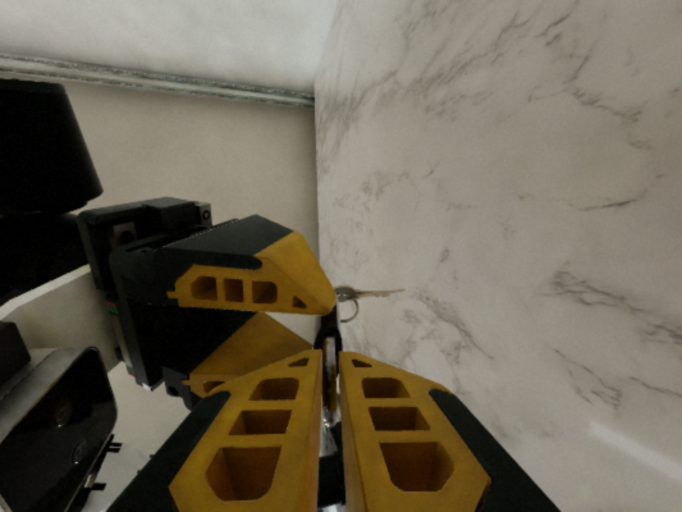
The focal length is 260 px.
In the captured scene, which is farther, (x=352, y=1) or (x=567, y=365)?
(x=352, y=1)

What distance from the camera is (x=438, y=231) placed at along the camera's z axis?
220 mm

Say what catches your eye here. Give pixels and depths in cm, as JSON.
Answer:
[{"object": "keys", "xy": [347, 291], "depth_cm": 15.7}]

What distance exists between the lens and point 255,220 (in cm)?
13.5

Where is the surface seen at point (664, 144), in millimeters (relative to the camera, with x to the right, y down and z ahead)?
(115, -40, 99)

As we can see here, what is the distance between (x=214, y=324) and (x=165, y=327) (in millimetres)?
29

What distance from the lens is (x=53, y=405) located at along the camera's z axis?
7.5 cm

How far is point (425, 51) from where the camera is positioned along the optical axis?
0.747 feet

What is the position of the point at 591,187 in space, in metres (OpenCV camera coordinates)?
(0.109, -0.030, 0.120)

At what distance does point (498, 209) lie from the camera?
0.165m

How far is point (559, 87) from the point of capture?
131 millimetres

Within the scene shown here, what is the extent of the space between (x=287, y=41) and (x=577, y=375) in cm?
66.0

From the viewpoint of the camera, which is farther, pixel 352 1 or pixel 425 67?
pixel 352 1

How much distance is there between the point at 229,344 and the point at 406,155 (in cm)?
22.7

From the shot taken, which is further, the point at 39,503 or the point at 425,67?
the point at 425,67

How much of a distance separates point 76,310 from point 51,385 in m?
0.043

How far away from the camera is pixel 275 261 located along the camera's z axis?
0.101 m

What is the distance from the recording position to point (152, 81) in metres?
0.583
